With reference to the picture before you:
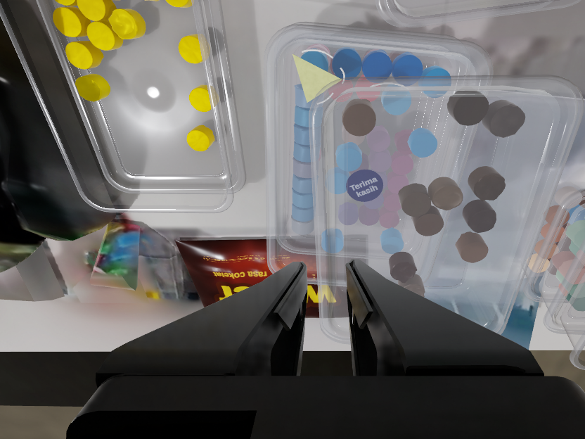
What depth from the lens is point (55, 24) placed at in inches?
8.42

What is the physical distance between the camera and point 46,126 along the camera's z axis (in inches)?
9.61

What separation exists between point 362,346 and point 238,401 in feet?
0.228

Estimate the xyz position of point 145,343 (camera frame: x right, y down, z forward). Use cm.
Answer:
(-2.3, 1.9, 5.9)

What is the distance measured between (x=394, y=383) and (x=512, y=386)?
0.016 meters

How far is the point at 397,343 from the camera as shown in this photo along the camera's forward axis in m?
0.053

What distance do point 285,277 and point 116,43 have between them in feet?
0.692

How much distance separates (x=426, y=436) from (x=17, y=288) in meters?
0.415

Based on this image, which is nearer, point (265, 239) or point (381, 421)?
point (381, 421)

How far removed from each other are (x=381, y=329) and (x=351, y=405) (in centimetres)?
2.4

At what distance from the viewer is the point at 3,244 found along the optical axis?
0.242 meters

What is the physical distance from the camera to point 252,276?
1.068 ft

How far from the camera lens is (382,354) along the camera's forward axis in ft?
0.215

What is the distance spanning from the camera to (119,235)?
314 mm

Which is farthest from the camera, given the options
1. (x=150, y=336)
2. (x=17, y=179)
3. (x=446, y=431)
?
(x=17, y=179)

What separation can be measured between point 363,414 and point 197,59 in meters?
0.227

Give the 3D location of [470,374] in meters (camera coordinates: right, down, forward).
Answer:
(0.027, 0.022, 0.046)

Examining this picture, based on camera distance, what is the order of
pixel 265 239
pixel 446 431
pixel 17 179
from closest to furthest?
pixel 446 431 < pixel 17 179 < pixel 265 239

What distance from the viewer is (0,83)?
21.2 centimetres

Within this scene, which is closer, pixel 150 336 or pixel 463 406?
pixel 463 406

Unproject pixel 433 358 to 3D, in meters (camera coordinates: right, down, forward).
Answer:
(0.022, 0.021, 0.049)

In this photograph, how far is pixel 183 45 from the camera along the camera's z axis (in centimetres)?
20.8
